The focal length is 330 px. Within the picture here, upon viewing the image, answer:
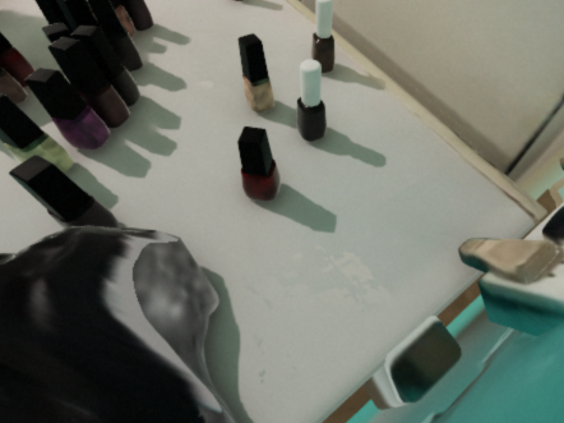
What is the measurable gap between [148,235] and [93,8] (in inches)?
10.01

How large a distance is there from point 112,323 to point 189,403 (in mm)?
55

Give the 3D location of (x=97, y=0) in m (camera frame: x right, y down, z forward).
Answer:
(-0.170, -0.209, 0.329)

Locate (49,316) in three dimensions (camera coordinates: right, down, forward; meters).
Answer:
(-0.101, 0.042, 0.194)

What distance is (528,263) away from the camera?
0.603 ft

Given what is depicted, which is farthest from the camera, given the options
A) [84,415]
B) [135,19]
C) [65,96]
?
[135,19]

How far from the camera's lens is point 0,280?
0.645 feet

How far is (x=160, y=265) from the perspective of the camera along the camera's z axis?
222mm

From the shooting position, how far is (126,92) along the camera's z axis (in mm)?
351

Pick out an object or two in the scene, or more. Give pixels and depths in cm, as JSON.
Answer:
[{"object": "white power strip", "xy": [539, 266], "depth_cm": 18.6}]

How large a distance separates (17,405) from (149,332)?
49 millimetres

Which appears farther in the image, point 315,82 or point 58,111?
point 58,111

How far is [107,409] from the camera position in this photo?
7.51 inches

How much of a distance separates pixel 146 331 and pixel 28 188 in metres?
0.114

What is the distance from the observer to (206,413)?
0.663 ft

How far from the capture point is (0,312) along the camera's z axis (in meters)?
0.188

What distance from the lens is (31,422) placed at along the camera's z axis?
174mm

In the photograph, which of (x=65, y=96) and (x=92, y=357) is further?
(x=65, y=96)
